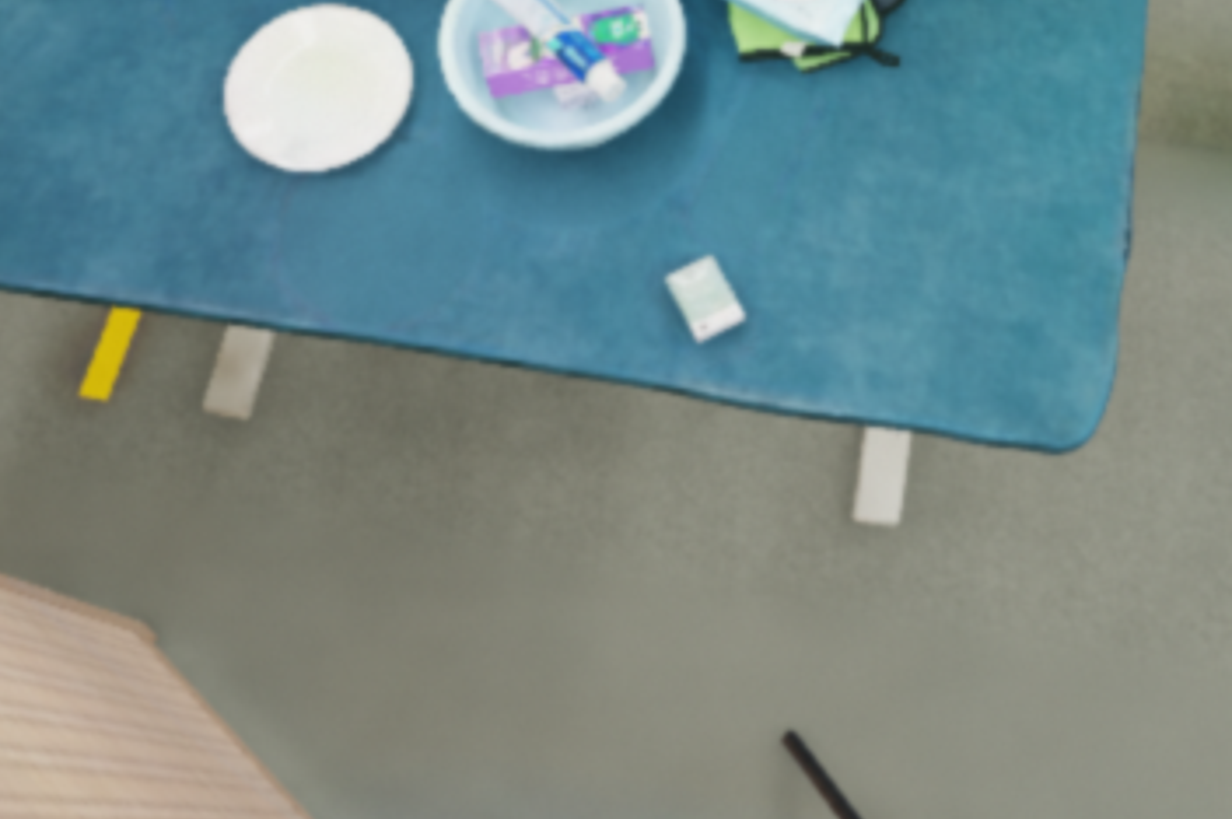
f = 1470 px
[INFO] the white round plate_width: 0.20m
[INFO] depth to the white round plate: 1.64m
